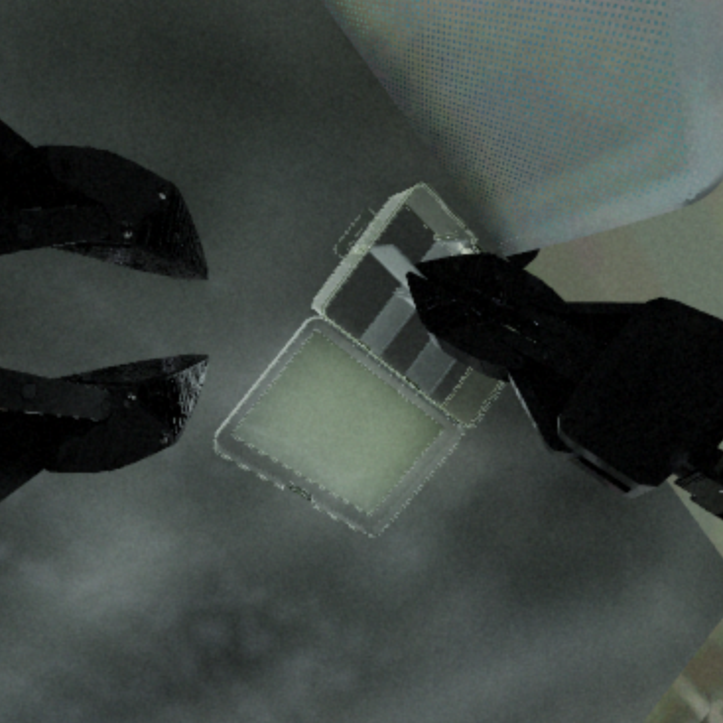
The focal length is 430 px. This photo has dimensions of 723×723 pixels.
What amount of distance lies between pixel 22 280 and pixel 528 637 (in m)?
0.601

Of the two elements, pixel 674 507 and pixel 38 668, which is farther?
pixel 674 507

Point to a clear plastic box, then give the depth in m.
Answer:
(310, 396), 0.322 m

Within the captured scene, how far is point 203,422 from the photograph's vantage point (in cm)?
32.4

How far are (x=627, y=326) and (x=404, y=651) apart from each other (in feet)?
1.334

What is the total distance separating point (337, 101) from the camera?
30.5cm

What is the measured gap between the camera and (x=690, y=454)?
0.560ft

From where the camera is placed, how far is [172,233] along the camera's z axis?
0.146 metres

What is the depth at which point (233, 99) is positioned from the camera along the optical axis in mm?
283

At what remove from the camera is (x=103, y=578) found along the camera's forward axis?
0.325 m

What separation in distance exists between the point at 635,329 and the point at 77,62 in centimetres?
34.1

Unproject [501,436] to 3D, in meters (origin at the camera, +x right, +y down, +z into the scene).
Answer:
(0.137, 0.071, 0.426)

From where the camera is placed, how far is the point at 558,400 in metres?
0.217

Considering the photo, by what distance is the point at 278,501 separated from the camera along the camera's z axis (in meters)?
0.360

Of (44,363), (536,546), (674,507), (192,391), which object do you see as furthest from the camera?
(674,507)

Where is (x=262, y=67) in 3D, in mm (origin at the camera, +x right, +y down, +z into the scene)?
(-67, -200, 284)

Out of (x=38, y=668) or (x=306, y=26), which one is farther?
(x=38, y=668)

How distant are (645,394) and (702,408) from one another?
20 millimetres
